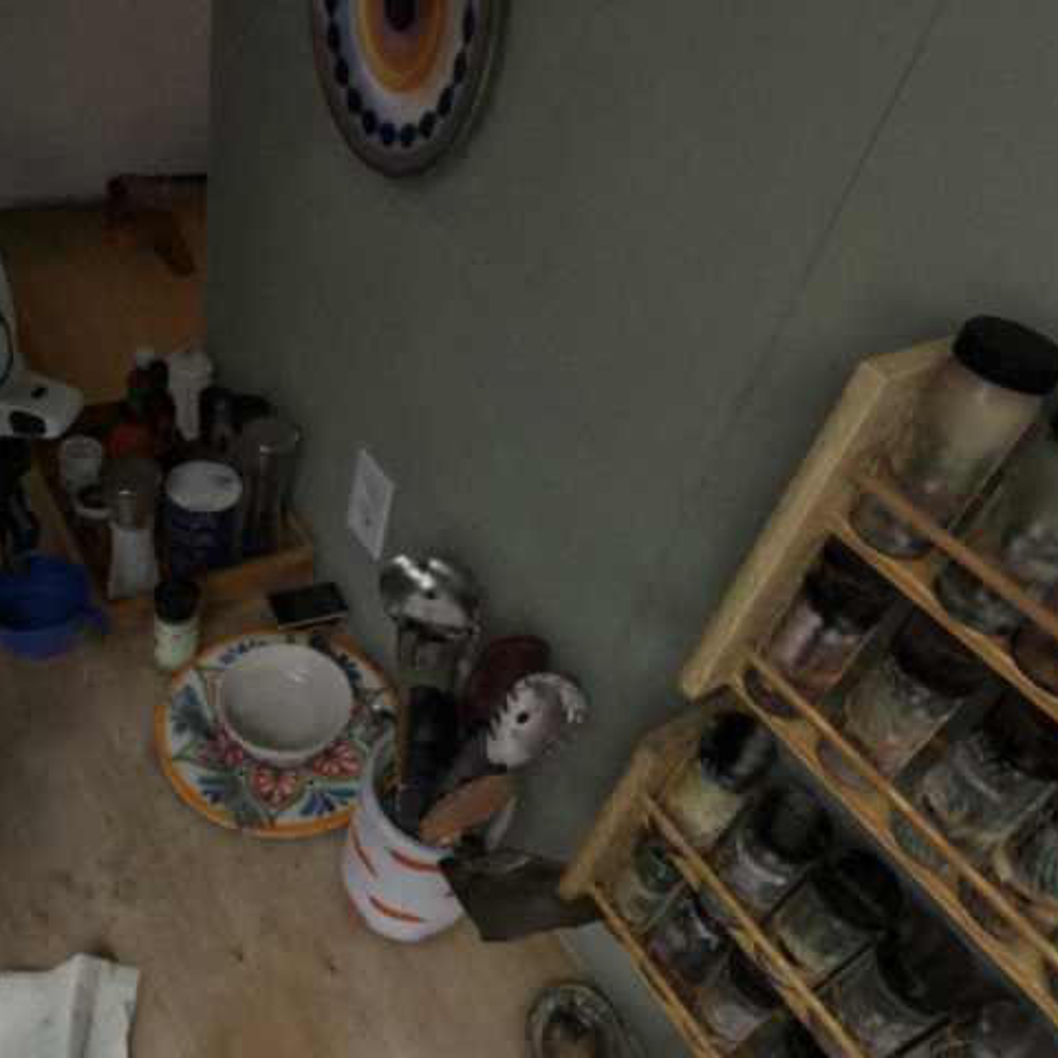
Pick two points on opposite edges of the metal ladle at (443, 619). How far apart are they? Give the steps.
True size ≈ 6.2 cm
Edge pixels: (418, 639), (475, 597)
Apparent size = √((475 − 418)² + (639 − 597)²) = 71 px
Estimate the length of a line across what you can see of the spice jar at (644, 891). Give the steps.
True size ≈ 5.0 cm
Edge pixels: (615, 862), (663, 910)
Apparent size = √((663 − 615)² + (910 − 862)²) = 68 px
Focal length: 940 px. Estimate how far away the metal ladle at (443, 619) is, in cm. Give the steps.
Distance from the camera = focal length × true size ÷ apparent size = 940 × 6.2 ÷ 71 = 82.1 cm
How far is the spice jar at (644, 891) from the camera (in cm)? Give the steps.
Distance from the camera = focal length × true size ÷ apparent size = 940 × 5.0 ÷ 68 = 69.1 cm
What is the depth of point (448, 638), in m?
0.826
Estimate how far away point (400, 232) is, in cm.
86.3
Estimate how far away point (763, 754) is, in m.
0.584
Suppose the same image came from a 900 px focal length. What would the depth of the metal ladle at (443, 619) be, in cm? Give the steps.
Distance from the camera = focal length × true size ÷ apparent size = 900 × 6.2 ÷ 71 = 78.6 cm
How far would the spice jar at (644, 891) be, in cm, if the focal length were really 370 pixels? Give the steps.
Distance from the camera = focal length × true size ÷ apparent size = 370 × 5.0 ÷ 68 = 27.2 cm
